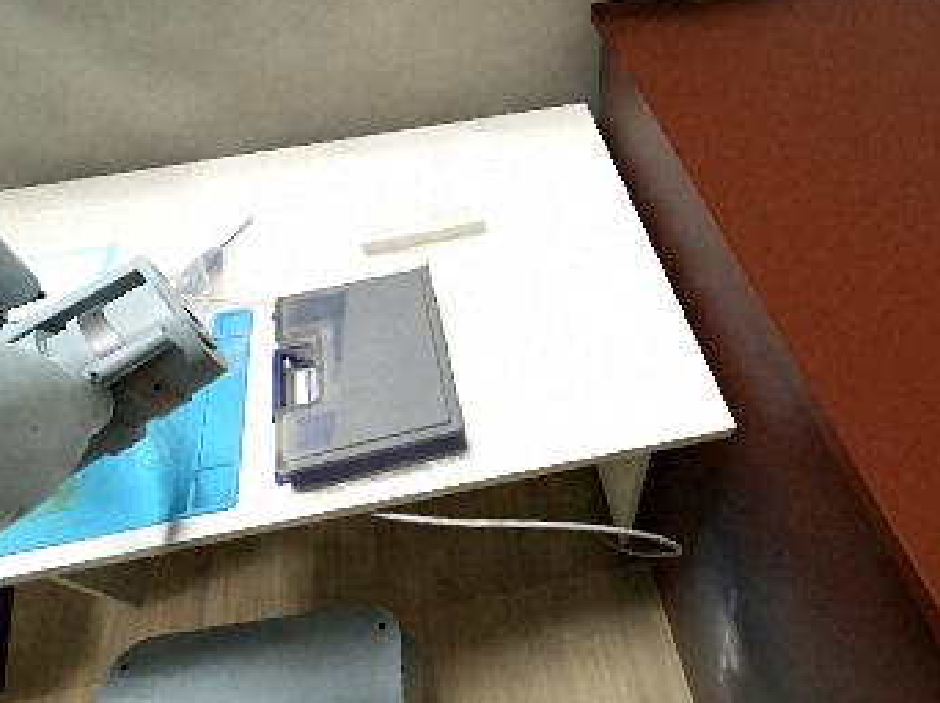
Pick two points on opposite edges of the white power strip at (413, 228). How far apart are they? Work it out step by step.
Physical span ≈ 17.7 cm
Edges: (360, 239), (483, 216)
Apparent span = √((483 - 360)² + (239 - 216)²) = 125 px
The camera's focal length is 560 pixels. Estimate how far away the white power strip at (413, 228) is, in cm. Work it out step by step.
Distance from the camera = focal length × physical span / apparent span = 560 × 17.7 / 125 = 79.3 cm
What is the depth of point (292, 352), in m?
0.666
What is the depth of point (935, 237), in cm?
57.4
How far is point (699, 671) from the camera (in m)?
1.086
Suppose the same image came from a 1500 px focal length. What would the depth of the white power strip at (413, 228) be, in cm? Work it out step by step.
Distance from the camera = focal length × physical span / apparent span = 1500 × 17.7 / 125 = 212.4 cm
